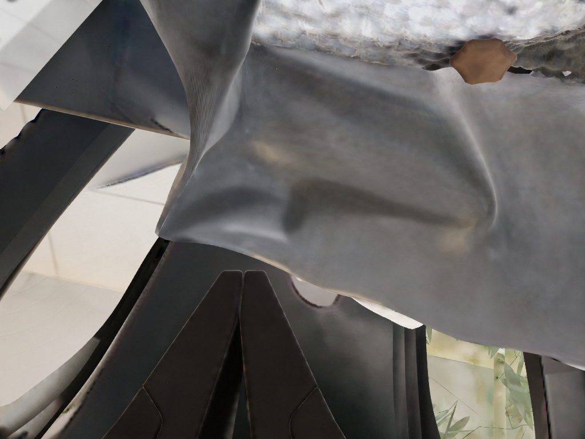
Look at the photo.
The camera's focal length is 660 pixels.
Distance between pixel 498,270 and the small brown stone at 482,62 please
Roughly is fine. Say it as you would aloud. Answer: Three inches.
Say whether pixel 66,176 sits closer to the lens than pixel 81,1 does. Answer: No.
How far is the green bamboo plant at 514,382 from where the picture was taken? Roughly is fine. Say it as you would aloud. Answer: Thirty-nine inches.
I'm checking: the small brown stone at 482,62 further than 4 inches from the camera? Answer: Yes.
